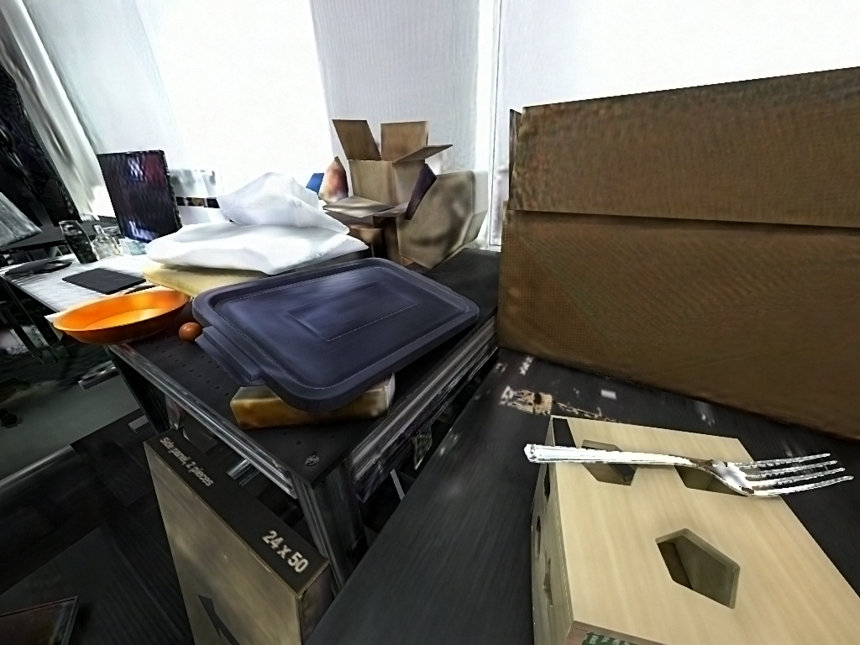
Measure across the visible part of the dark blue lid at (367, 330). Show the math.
Real size ≈ 37.5 cm
Edges: (215, 360), (478, 309)
Apparent size = sqrt((478 - 215)^2 + (360 - 309)^2) = 268 px
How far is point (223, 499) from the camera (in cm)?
45.8
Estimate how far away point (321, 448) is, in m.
0.336
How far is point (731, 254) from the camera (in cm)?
39.2
